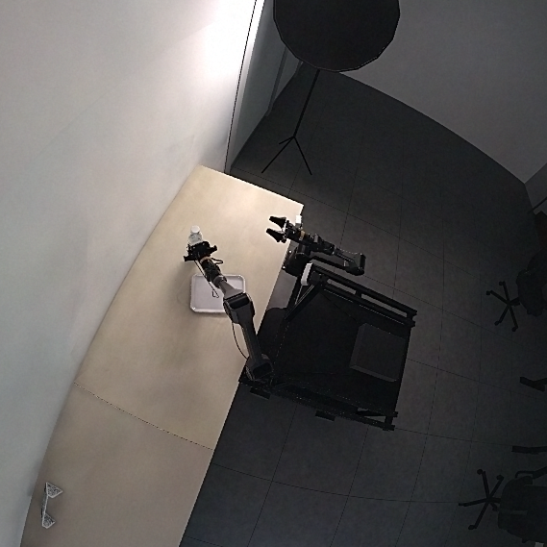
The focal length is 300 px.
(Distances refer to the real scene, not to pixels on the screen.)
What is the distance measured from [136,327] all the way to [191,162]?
3.169 ft

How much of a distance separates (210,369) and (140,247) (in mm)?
692

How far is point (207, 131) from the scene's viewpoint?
162.6 centimetres

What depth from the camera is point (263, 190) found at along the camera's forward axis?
1.768 m

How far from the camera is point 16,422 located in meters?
0.697

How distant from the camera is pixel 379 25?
48.80 inches

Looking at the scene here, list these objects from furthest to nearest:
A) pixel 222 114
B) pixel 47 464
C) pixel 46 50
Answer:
pixel 222 114
pixel 47 464
pixel 46 50

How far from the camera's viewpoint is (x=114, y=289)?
50.89 inches

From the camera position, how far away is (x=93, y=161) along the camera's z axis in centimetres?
76.5

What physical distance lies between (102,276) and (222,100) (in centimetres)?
123.0

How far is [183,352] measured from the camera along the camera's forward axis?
1.287 m

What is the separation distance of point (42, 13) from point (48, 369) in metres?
1.101

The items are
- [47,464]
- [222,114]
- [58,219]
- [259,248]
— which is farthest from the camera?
[222,114]

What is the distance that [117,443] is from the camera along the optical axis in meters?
1.039

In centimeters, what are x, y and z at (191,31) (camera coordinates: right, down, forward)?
(-31.7, -92.2, 87.0)

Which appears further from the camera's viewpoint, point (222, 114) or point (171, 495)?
point (222, 114)

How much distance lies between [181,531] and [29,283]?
1144 mm

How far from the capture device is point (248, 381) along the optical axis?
127.4 centimetres

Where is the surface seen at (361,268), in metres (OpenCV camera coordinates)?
(0.419, -0.022, 1.397)

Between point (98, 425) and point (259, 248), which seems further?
point (259, 248)

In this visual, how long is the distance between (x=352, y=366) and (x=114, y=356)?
3.670 feet

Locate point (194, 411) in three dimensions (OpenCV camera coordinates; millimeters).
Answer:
(-340, 598, 1188)

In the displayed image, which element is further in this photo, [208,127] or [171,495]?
[208,127]
